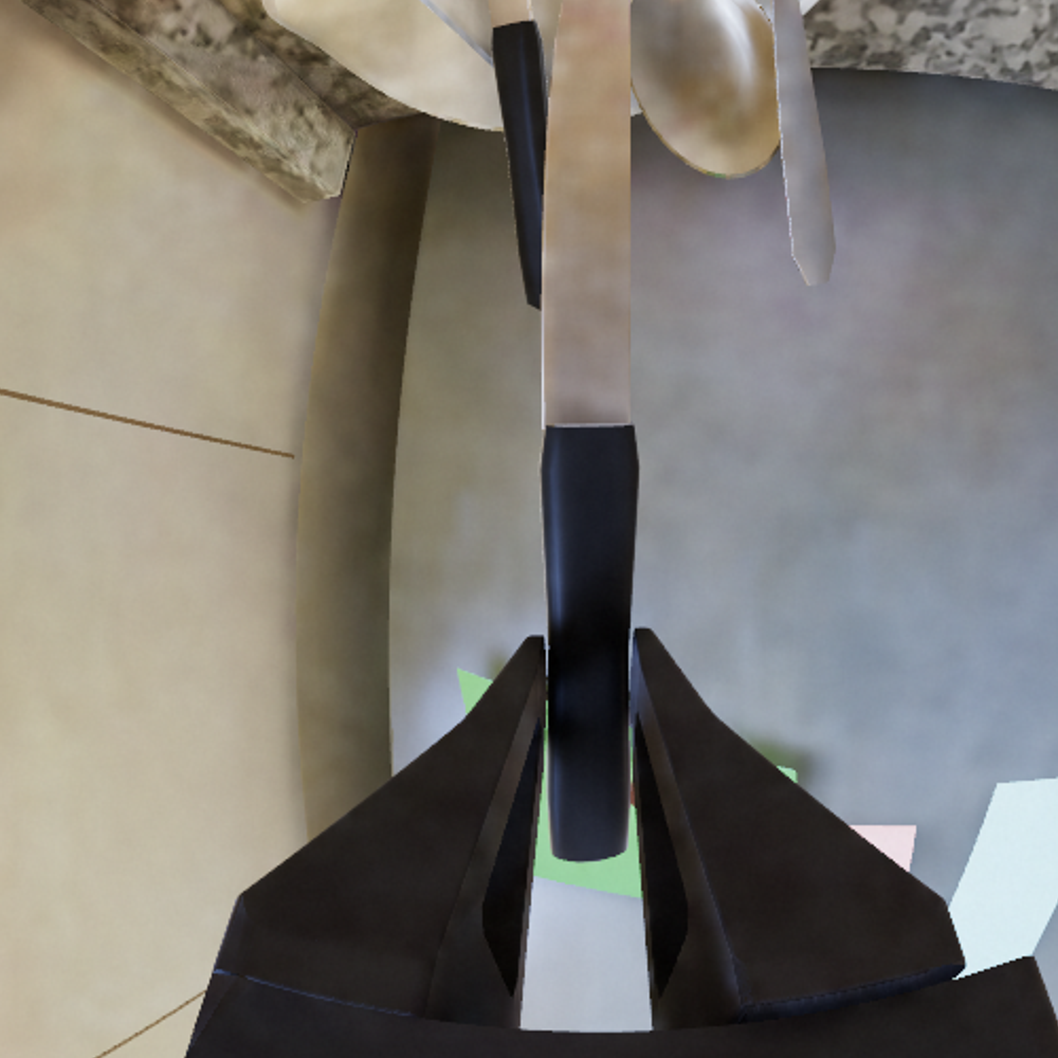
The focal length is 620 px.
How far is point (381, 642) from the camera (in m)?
0.304
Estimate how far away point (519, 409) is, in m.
0.290
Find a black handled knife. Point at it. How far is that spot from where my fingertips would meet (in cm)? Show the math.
Where the fingertips would meet: at (588, 657), depth ≈ 11.2 cm
Black handled knife: at (597, 650), depth ≈ 10.2 cm
Forward = object depth - fingertip depth = 10.2 - 11.2 = -1.0 cm
Right of the fingertips ≈ 0.2 cm
Down from the fingertips ≈ -0.4 cm
Straight-line distance = √(forward² + right² + down²) = √((-1.0)² + 0.2² + (-0.4)²) = 1.1 cm
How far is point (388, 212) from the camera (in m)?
0.336
